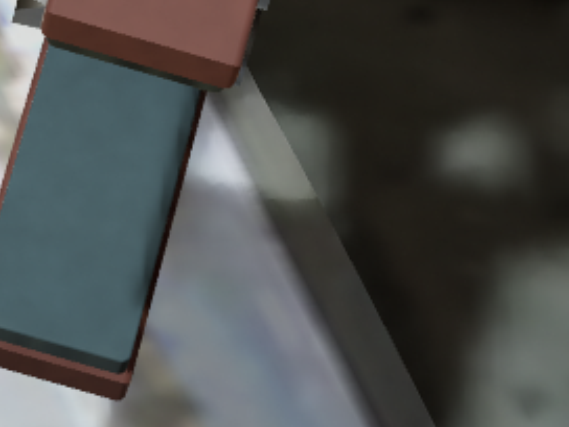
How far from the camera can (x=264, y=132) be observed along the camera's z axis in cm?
60.5

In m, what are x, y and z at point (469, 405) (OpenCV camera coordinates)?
(0.027, 0.028, 0.586)

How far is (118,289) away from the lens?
18.73 inches

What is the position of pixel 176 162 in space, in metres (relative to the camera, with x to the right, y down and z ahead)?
(-0.013, -0.006, 0.487)

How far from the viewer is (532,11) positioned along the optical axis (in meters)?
0.65

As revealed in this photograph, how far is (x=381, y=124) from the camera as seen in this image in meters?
0.62

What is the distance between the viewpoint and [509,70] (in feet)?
2.08

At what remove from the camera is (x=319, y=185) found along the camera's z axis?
1.996 ft

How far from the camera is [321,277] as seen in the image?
58.7cm

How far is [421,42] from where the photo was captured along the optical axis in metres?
0.64

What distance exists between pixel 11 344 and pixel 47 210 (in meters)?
0.02

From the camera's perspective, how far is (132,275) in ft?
1.57

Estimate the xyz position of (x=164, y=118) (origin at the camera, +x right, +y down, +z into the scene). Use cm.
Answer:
(-1.5, -1.2, 49.0)

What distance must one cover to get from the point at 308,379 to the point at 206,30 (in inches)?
6.40
